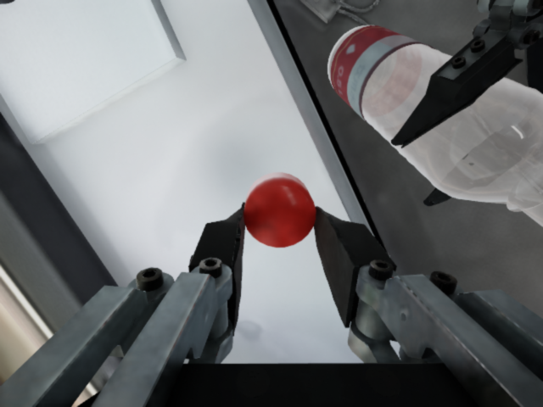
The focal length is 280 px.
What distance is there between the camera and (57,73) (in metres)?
0.263

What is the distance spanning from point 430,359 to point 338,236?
3.8 centimetres

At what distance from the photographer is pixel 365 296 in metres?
0.068

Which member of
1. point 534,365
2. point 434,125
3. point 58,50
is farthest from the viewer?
point 58,50

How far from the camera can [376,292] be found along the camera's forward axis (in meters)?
0.065

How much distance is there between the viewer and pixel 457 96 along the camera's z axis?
129mm

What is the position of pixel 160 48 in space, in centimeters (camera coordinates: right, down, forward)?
(-9.3, -13.1, 23.7)

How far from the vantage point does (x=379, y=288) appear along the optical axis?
0.209 ft

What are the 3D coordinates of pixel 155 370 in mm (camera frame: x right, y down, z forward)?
(-15, 21, 36)

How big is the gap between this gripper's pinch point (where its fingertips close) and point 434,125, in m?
0.087

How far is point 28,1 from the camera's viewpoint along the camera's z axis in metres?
0.248

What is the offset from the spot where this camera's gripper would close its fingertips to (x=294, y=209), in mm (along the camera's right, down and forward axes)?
(6, -1, -17)

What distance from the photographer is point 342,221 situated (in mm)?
101

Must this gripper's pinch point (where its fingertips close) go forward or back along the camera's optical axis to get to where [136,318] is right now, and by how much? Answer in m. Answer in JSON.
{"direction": "back", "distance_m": 0.083}

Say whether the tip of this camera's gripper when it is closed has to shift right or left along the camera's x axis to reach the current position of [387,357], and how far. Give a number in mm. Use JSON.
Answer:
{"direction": "right", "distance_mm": 24}

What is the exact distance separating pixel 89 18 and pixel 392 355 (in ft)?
1.054

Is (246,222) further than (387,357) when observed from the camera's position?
Yes

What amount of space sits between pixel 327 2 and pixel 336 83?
0.392 m

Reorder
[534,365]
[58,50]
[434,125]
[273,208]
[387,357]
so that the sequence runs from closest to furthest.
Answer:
[534,365], [387,357], [273,208], [434,125], [58,50]

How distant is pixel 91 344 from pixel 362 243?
0.229 feet

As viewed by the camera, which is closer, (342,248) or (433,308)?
(433,308)

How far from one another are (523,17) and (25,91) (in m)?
0.385

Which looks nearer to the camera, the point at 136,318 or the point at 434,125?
the point at 136,318

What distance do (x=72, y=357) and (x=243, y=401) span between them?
0.077 ft

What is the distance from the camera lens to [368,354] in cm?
6.9

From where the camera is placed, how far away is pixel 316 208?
123 millimetres

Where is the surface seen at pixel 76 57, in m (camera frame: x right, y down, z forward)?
(-0.177, -0.133, 0.254)
